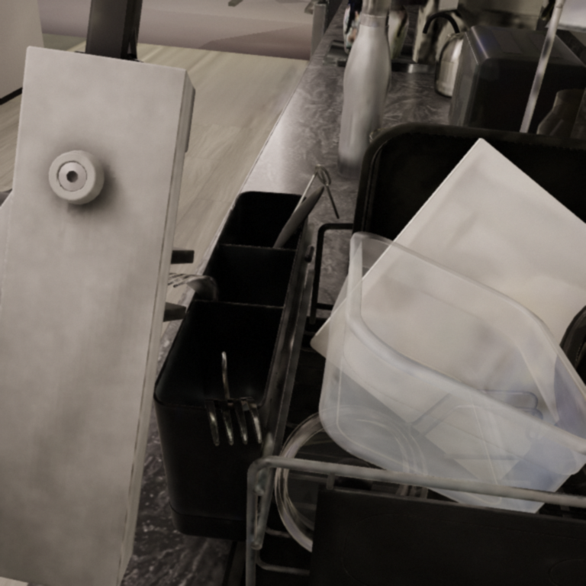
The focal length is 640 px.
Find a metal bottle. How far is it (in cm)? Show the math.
Location: (367, 53)
Endpoints: (343, 86), (388, 92)
Size in pixels = √((388 − 343)² + (92 − 86)²) = 45 px
Actual size ≈ 6.4 cm
Distance from the camera = focal length × actual size / size in pixels = 640 × 6.4 / 45 = 91.0 cm
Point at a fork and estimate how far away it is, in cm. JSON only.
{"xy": [203, 284], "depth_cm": 39.1}
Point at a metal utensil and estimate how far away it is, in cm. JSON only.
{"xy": [316, 169], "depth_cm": 51.7}
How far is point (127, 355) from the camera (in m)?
0.156
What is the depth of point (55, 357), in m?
0.156
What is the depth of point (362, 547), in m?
0.314
